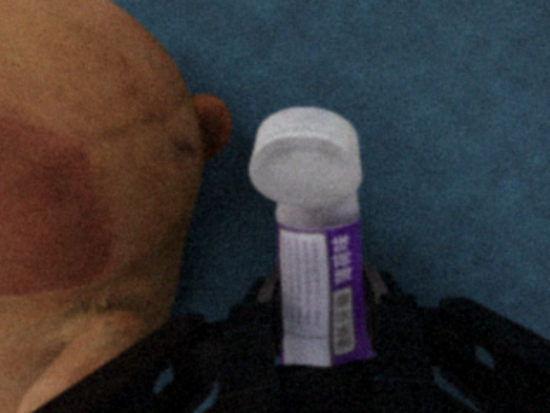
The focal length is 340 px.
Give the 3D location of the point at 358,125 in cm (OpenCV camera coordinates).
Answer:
(5.3, -5.0, 20.4)

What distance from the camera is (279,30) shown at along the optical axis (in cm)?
20.4

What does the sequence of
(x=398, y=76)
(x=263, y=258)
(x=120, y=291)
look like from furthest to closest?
(x=263, y=258) > (x=398, y=76) > (x=120, y=291)

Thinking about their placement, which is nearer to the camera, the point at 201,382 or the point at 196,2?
the point at 201,382

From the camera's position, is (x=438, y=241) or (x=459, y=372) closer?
(x=459, y=372)

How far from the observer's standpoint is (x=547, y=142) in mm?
189

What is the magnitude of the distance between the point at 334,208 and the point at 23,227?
8.2 centimetres

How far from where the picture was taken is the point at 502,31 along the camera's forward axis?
0.185 metres

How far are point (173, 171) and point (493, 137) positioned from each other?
0.190 meters

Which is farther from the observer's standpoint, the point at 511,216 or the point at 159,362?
the point at 511,216

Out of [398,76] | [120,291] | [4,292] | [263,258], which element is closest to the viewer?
[4,292]

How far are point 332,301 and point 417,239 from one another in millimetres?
109

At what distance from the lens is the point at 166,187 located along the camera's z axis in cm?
10.4

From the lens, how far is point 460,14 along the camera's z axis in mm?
187

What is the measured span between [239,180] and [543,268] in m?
0.207

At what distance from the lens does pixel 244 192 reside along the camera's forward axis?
0.220m

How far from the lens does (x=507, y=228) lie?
199mm

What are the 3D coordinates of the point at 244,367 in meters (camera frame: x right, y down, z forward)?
(-0.006, 0.035, 0.077)

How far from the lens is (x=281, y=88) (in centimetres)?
20.8

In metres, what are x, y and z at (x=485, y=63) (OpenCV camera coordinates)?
(0.128, -0.087, 0.189)

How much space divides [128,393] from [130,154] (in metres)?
0.057

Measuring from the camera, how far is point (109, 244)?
95 mm
